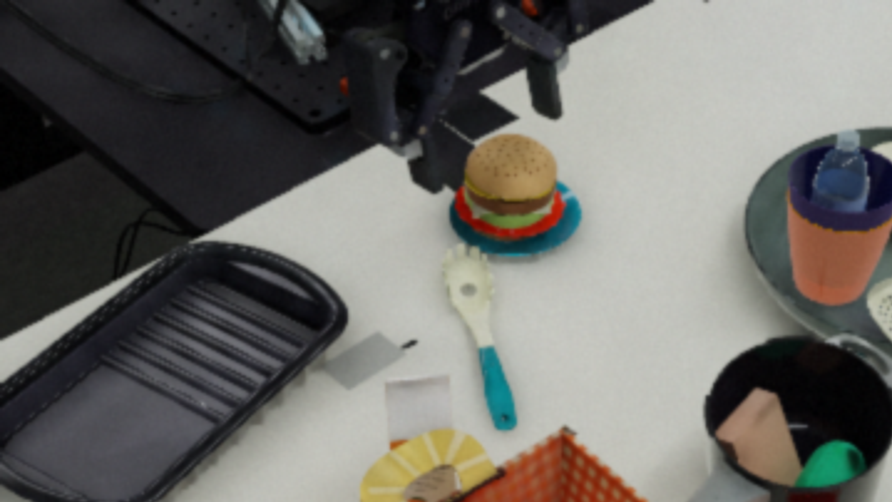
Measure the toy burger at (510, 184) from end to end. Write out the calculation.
Physical size ≈ 7.8 cm
Edges: (510, 134), (510, 241)
Size in the image = 241 - 134 = 107 px
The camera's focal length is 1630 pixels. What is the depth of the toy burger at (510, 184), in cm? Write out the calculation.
Distance from the camera = focal length · physical size / size in the image = 1630 · 7.8 / 107 = 118.8 cm
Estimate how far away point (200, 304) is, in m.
1.150
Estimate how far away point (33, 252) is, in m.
2.368
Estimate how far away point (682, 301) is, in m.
1.172
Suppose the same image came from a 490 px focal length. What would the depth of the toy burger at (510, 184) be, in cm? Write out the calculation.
Distance from the camera = focal length · physical size / size in the image = 490 · 7.8 / 107 = 35.7 cm
